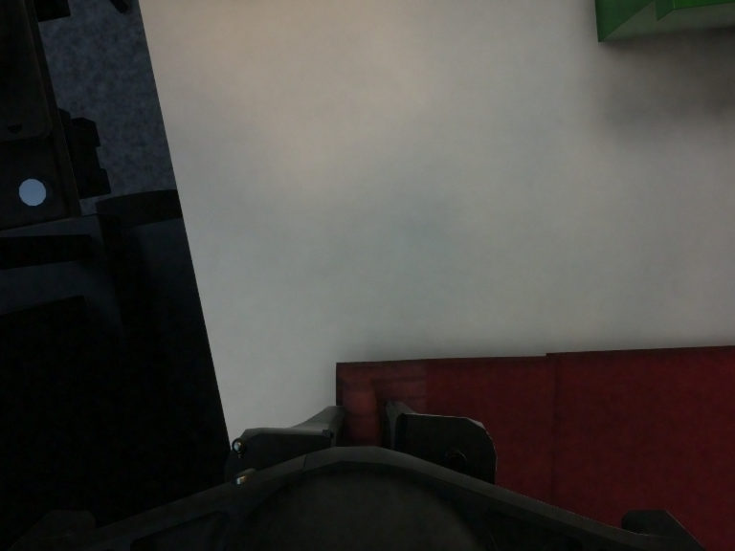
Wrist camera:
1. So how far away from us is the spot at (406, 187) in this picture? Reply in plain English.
Maybe 20.9 centimetres.
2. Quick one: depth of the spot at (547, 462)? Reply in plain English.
The spot at (547, 462) sits about 21.3 centimetres away.
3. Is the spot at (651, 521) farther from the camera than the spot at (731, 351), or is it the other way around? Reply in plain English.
Looks like the spot at (731, 351).
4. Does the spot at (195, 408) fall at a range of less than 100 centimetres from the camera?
yes
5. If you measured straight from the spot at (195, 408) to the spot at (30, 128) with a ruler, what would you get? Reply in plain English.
It comes to 66.8 centimetres.
